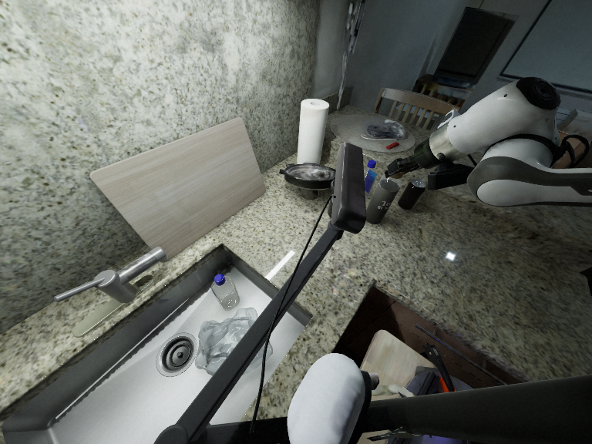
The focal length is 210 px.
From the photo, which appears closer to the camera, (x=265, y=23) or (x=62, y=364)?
(x=62, y=364)

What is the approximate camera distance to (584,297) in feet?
2.131

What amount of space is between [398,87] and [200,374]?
261.1cm

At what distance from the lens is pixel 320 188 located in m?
0.771

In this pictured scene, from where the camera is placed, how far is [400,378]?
20.95 inches

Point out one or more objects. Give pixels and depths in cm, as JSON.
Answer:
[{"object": "round placemat", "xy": [352, 135], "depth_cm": 102.8}, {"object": "cutting board", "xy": [149, 196], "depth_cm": 56.7}, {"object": "bottle", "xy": [378, 210], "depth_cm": 74.3}, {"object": "black can", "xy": [417, 189], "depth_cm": 78.4}, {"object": "paper towel roll", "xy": [312, 146], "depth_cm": 91.8}, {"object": "wooden chair", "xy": [425, 103], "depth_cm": 124.8}]

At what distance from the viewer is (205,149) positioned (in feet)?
2.133

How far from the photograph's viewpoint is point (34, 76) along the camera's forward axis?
1.156 feet

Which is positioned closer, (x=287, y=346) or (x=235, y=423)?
(x=235, y=423)

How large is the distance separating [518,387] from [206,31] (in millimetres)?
780

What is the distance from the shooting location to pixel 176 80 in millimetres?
518

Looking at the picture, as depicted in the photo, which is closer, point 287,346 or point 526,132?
point 526,132

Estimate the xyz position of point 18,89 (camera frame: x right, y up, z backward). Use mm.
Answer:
(-465, 222, -347)

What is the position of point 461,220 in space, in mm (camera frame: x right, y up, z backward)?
(673, 8, -843)

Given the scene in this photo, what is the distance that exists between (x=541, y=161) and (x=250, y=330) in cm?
53.2

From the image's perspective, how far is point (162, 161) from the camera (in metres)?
0.569

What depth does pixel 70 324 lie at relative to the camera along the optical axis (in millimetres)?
515

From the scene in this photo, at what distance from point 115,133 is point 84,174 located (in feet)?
0.377
